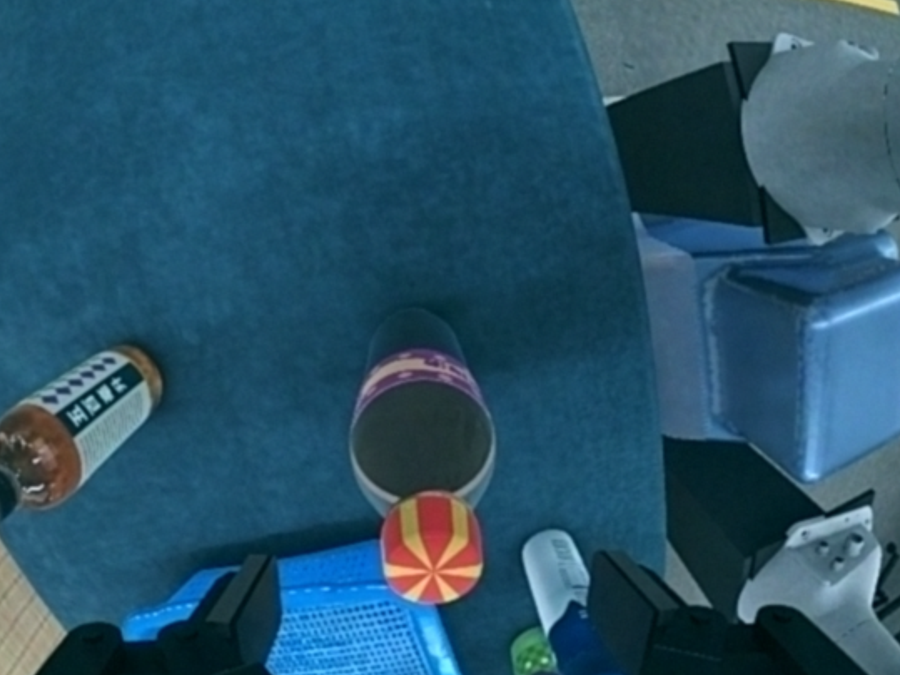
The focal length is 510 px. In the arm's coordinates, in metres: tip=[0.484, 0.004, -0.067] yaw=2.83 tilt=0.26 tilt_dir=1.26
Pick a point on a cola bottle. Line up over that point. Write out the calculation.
Cola bottle: pixel (444, 418)
Spot straight below the gripper: (434, 560)
Error right in the image ≈ 0.006 m
Error up in the image ≈ 0.020 m
Image right, in the arm's axes = (cos(yaw), sin(yaw)) = (cos(2.83), sin(2.83)) = (-0.952, 0.307)
Image up, in the arm's axes = (-sin(yaw), cos(yaw)) = (-0.307, -0.952)
Move = error right × image right + error up × image up = 0.006 × (-0.952, 0.307) + 0.020 × (-0.307, -0.952) = (-0.012, -0.017) m
New position = tip + move = (0.484, 0.004) + (-0.012, -0.017) = (0.472, -0.013) m
Length of the move = √((-0.012)² + (-0.017)²) = 0.021 m
Lined up to begin with (within 0.02 m)? 0.021 ≥ 0.02, so no
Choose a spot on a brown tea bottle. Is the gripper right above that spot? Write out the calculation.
Brown tea bottle: pixel (119, 401)
Spot straight below the gripper: (434, 560)
Error right in the image ≈ -0.199 m
Error up in the image ≈ -0.021 m (measured in the arm's xy plane; from this camera angle, the point appears above the landing spot)
Image right, in the arm's axes = (cos(yaw), sin(yaw)) = (cos(2.83), sin(2.83)) = (-0.952, 0.307)
Image up, in the arm's axes = (-sin(yaw), cos(yaw)) = (-0.307, -0.952)
Move = error right × image right + error up × image up = -0.199 × (-0.952, 0.307) + (-0.021) × (-0.307, -0.952) = (0.196, -0.041) m
New position = tip + move = (0.484, 0.004) + (0.196, -0.041) = (0.680, -0.037) m
Length of the move = √(0.196² + (-0.041)²) = 0.200 m
Lined up (within 0.02 m)? 0.200 ≥ 0.02, so no
